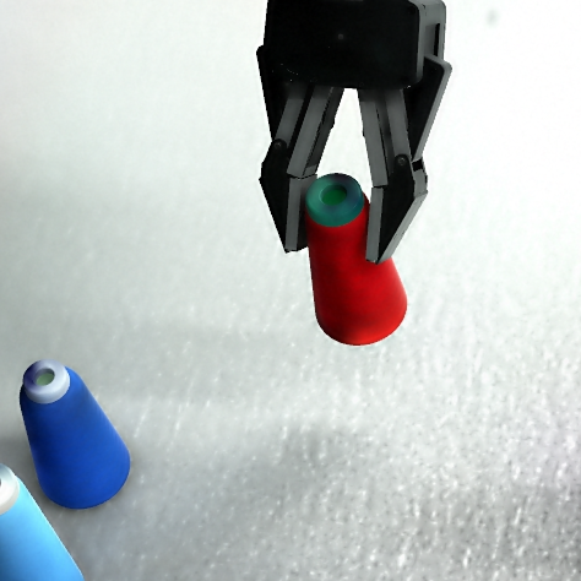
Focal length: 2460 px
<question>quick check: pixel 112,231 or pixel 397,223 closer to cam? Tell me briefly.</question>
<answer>Should be pixel 397,223.</answer>
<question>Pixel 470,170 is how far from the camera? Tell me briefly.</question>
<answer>Close to 1.42 m.</answer>
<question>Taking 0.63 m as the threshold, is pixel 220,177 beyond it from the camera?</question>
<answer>Yep</answer>
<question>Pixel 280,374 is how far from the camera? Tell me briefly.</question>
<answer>Pixel 280,374 sits about 1.36 m away.</answer>
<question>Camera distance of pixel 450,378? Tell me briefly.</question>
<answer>The depth is 1.34 m.</answer>
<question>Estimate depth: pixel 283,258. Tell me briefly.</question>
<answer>Approximately 1.41 m.</answer>
